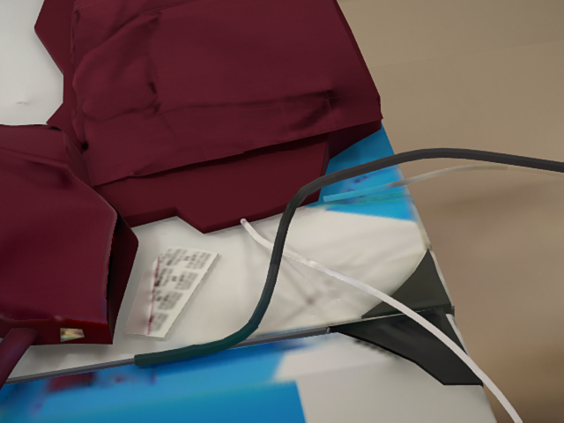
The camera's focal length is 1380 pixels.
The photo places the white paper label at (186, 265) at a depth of 80 centimetres.
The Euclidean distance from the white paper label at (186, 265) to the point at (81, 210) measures 7 centimetres.
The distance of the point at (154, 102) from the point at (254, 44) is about 9 centimetres.
